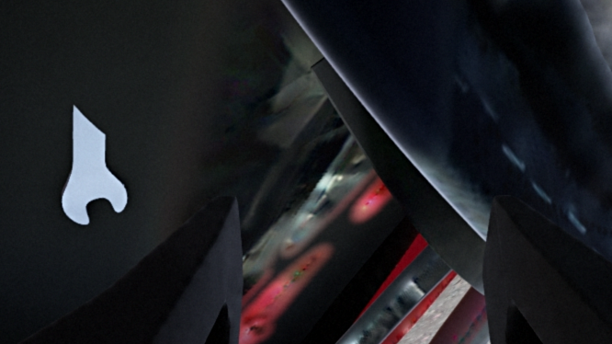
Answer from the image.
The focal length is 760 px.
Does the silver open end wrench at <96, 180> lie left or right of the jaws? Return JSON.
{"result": "left"}
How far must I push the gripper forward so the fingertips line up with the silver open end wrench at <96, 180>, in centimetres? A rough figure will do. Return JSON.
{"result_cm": 12}
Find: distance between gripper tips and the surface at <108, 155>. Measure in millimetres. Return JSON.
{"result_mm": 164}
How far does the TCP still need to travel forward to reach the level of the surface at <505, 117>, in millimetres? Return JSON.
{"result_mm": 52}
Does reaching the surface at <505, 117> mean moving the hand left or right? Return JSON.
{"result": "right"}
